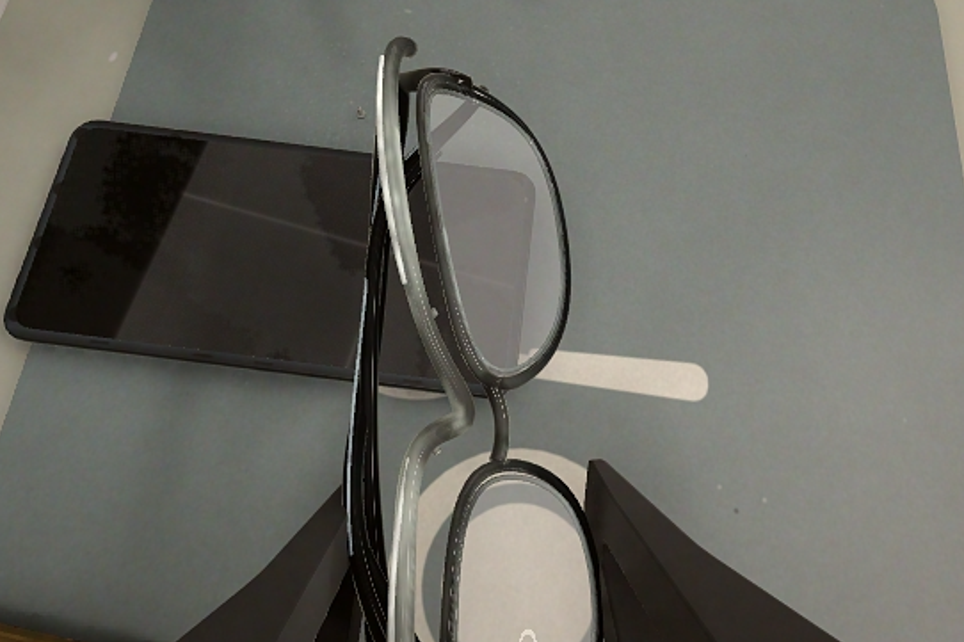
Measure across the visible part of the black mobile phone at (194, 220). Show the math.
Physical span ≈ 7.6 cm
Opposite edges: (177, 360), (206, 131)
Apparent span = √((206 - 177)² + (360 - 131)²) = 231 px
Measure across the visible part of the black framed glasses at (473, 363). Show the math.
Physical span ≈ 3.7 cm
Opposite edges: (353, 375), (552, 356)
Apparent span = √((552 - 353)² + (375 - 356)²) = 200 px
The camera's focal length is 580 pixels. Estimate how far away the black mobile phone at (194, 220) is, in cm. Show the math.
Depth = focal length × physical span / apparent span = 580 × 7.6 / 231 = 19.1 cm
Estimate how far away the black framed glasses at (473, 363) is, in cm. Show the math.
Depth = focal length × physical span / apparent span = 580 × 3.7 / 200 = 10.7 cm
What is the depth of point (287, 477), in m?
0.17
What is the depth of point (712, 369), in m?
0.18
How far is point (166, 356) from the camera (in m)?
0.17
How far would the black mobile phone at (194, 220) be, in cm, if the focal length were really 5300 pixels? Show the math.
Depth = focal length × physical span / apparent span = 5300 × 7.6 / 231 = 174.4 cm
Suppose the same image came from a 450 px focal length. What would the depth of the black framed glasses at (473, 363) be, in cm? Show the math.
Depth = focal length × physical span / apparent span = 450 × 3.7 / 200 = 8.3 cm
